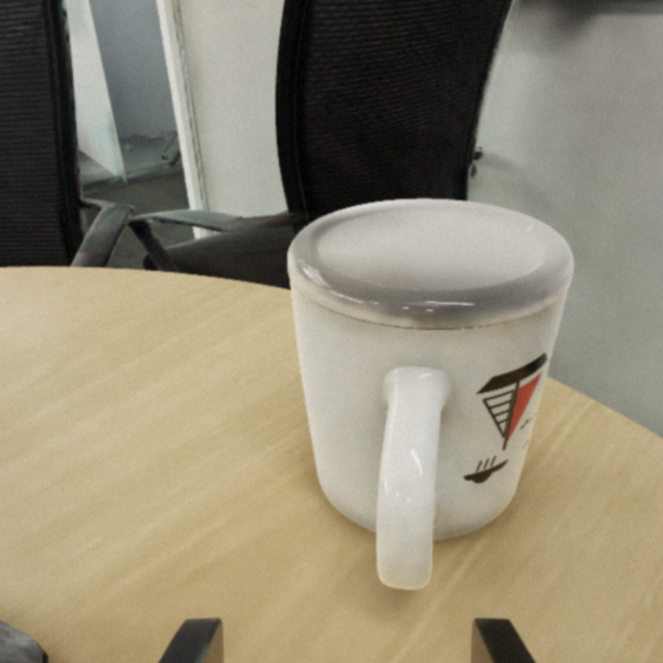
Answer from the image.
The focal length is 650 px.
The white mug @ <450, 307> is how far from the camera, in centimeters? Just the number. 19.0
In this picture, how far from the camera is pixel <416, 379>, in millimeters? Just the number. 198
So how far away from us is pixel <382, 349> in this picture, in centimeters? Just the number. 20.0
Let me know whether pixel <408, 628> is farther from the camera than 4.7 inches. yes
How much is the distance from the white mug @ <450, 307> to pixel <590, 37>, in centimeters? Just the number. 108.5
